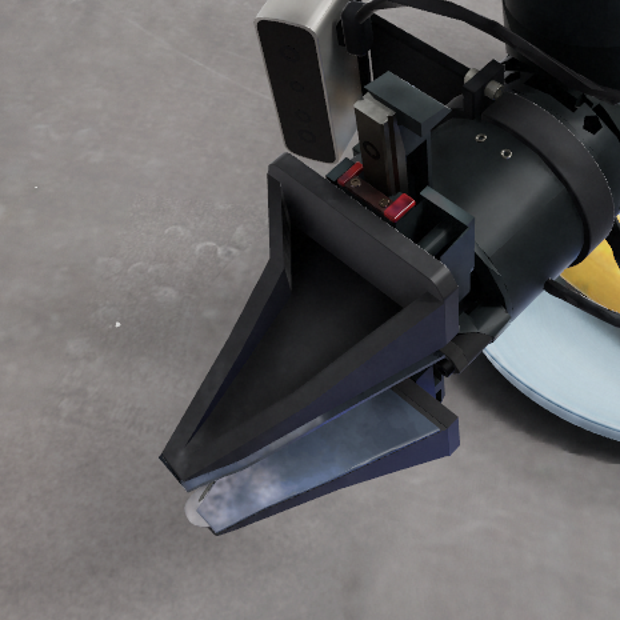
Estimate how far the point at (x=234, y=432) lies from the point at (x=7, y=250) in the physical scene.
approx 13.1 inches
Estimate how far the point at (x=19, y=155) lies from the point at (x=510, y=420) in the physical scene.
approx 12.9 inches
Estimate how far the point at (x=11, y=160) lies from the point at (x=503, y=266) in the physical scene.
approx 15.9 inches
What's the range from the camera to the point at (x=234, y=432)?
10.1 inches.
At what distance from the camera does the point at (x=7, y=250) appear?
That's 21.6 inches.
